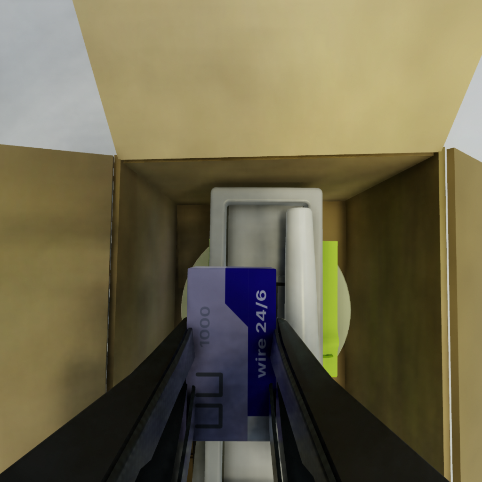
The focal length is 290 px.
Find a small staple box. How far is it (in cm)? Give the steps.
Location: (227, 321)
Edge pixels: (231, 266), (231, 441)
Size in pixels = 441 - 266 = 175 px
True size: about 5.1 cm
Depth = focal length * true size / size in pixels = 290 * 5.1 / 175 = 8.5 cm
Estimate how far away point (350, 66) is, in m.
0.099
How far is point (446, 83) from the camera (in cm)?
10.3
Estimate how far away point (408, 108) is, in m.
0.108
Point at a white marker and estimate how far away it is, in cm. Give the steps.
Location: (302, 314)
Edge pixels: (284, 285), (316, 284)
Size in pixels = sqrt((316 - 284)^2 + (285 - 284)^2) = 32 px
True size: about 1.4 cm
Depth = focal length * true size / size in pixels = 290 * 1.4 / 32 = 12.7 cm
